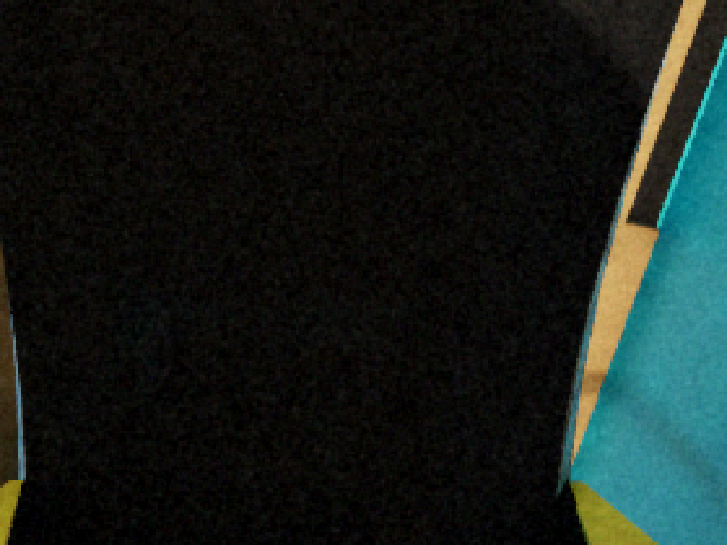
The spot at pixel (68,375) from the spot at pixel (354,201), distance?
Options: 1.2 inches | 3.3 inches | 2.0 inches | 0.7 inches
1.2 inches
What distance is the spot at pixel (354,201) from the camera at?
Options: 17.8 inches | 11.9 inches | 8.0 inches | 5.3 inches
5.3 inches
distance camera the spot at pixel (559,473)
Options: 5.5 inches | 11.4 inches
5.5 inches
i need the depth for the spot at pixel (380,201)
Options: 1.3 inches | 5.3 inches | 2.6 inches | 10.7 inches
5.3 inches
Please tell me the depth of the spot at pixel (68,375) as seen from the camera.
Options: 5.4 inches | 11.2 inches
5.4 inches
